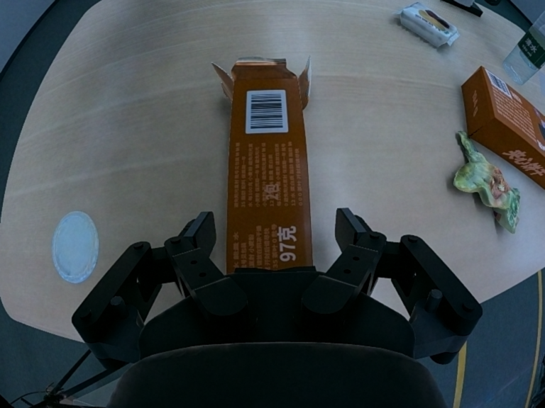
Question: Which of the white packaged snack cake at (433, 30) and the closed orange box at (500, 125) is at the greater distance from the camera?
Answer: The white packaged snack cake is further away.

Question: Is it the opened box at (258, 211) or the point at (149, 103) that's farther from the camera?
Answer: That's the point at (149, 103).

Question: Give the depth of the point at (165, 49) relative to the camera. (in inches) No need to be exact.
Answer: It's roughly 10 in from the lens.

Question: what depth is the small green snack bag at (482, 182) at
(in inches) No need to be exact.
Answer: It's 7 in away.

